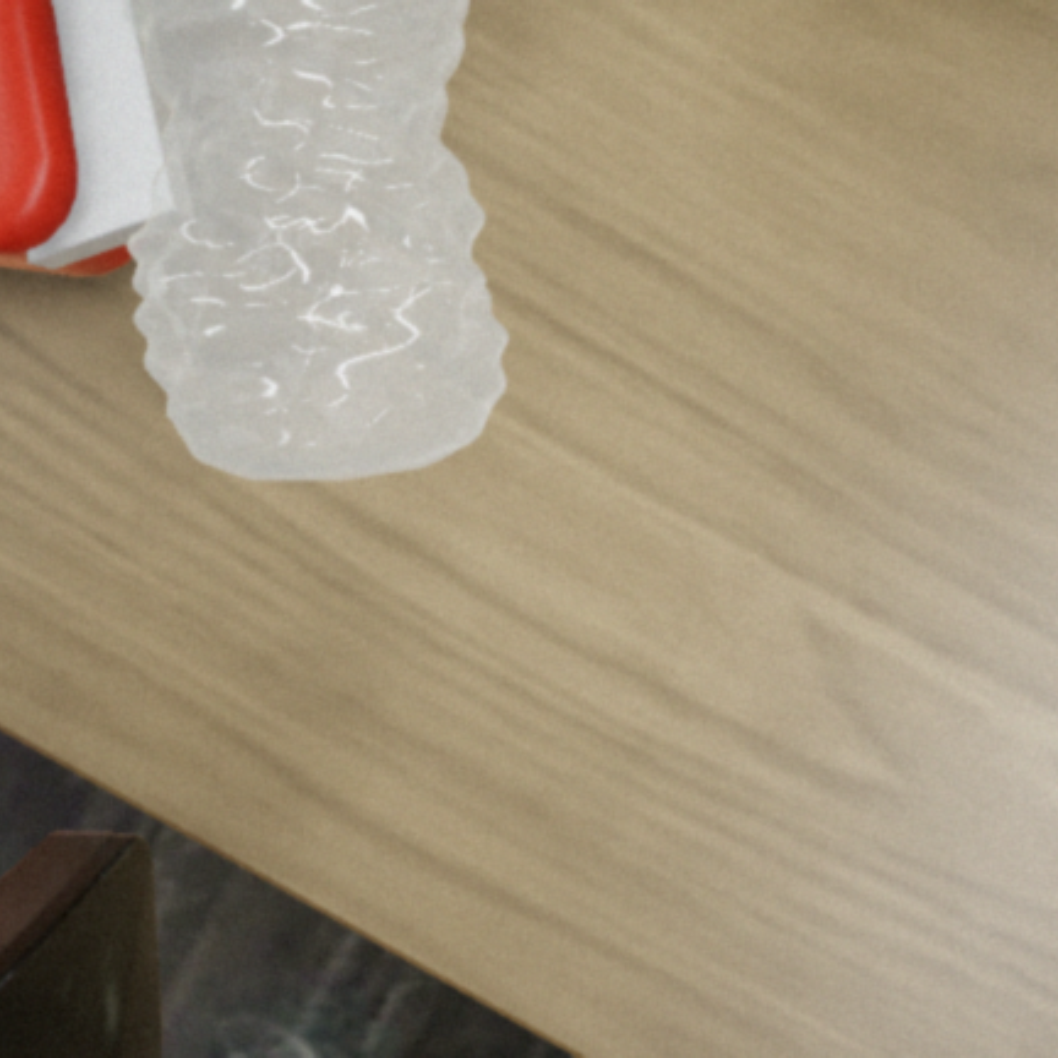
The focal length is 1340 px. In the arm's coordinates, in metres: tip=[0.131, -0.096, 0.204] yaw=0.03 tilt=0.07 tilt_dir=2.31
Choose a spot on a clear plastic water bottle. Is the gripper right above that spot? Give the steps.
Clear plastic water bottle: pixel (322, 371)
Spot straight below the gripper: (656, 618)
Gap right in the image ≈ -0.055 m
Gap up in the image ≈ 0.050 m
Image right, in the arm's axes = (cos(yaw), sin(yaw)) = (cos(0.03), sin(0.03)) = (1.000, 0.030)
Image up, in the arm's axes = (-sin(yaw), cos(yaw)) = (-0.030, 1.000)
Move = gap right * image right + gap up * image up = -0.055 * (1.000, 0.030) + 0.050 * (-0.030, 1.000) = (-0.057, 0.048) m
Target = tip + move = (0.131, -0.096) + (-0.057, 0.048) = (0.074, -0.048) m
Length of the move = sqrt((-0.057)^2 + 0.048^2) = 0.075 m
Lined up (within 0.02 m)? 0.075 >= 0.02, so no
